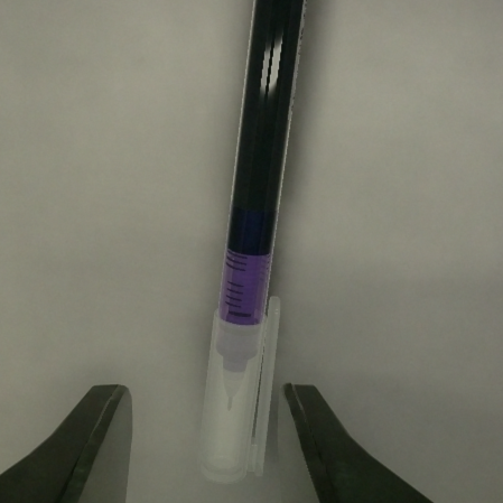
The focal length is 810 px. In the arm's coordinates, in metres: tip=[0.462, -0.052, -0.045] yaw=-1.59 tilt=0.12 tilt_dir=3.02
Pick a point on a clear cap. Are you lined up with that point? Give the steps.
Clear cap: at (226, 388)
Where the gripper would land: (211, 399)
Offset right in the picture ≈ 0.004 m
Offset up in the picture ≈ 0.004 m
Picture right, in the arm's axes = (cos(yaw), sin(yaw)) = (cos(-1.59), sin(-1.59)) = (-0.019, -1.000)
Picture up, in the arm's axes = (-sin(yaw), cos(yaw)) = (1.000, -0.019)
Move = offset right · picture right + offset up · picture up = 0.004 · (-0.019, -1.000) + 0.004 · (1.000, -0.019) = (0.004, -0.004) m
New position = tip + move = (0.462, -0.052) + (0.004, -0.004) = (0.466, -0.056) m
Length of the move = √(0.004² + (-0.004)²) = 0.006 m
Lined up (within 0.02 m)? 0.006 < 0.02, so yes
